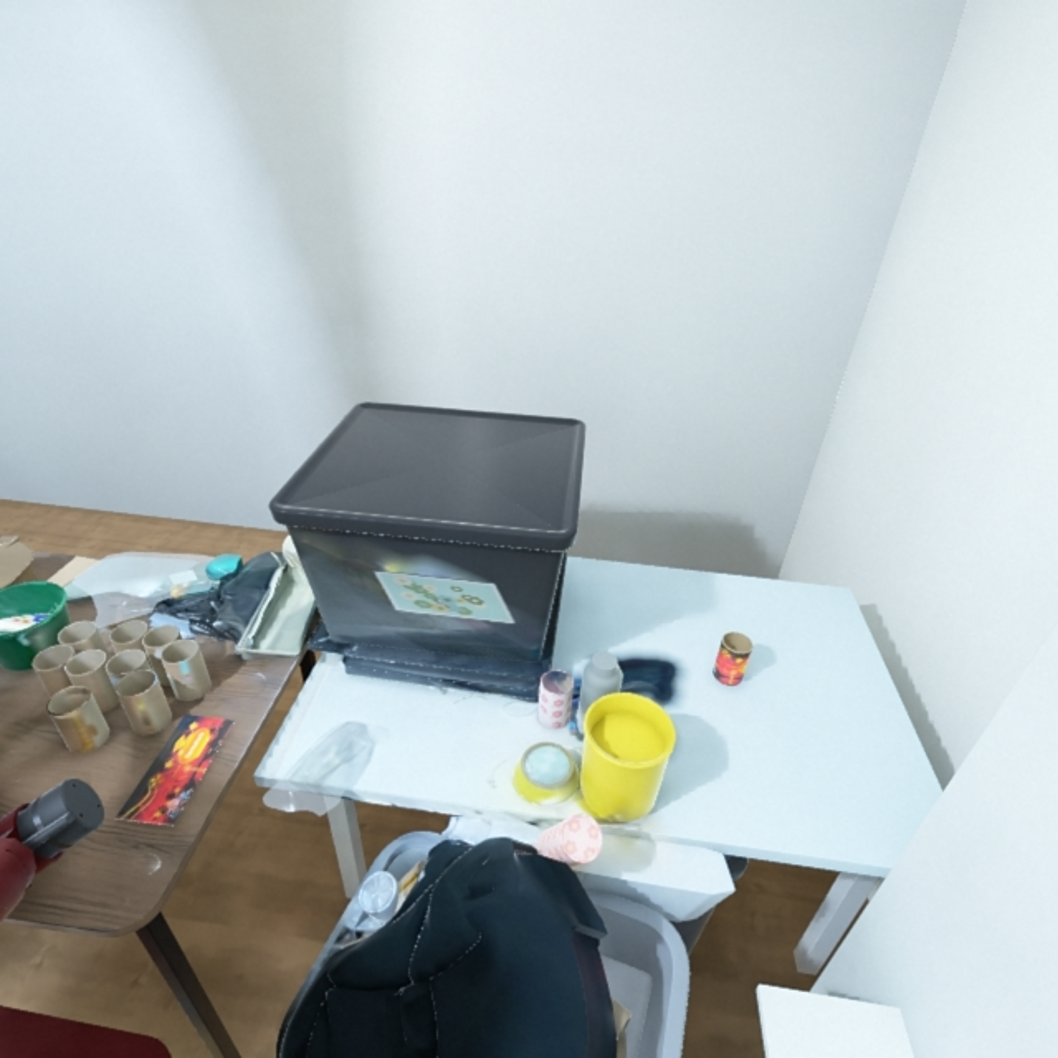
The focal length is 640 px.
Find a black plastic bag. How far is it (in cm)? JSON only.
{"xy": [257, 576], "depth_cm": 137.7}
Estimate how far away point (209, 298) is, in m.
2.361
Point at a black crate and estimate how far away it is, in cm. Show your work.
Position in the image: (471, 552)
Endpoints: (271, 514), (575, 542)
Apparent size = √((575 - 271)² + (542 - 514)²) = 305 px
Physical size ≈ 49.0 cm
Distance from the camera = focal length · physical size / apparent size = 640 · 49.0 / 305 = 102.8 cm
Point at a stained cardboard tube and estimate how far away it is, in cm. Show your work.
Position in the image: (75, 706)
Endpoints: (63, 689), (94, 750)
Apparent size = √((94 - 63)² + (750 - 689)²) = 68 px
Physical size ≈ 11.4 cm
Distance from the camera = focal length · physical size / apparent size = 640 · 11.4 / 68 = 107.3 cm
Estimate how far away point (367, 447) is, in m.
1.243
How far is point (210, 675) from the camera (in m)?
1.219
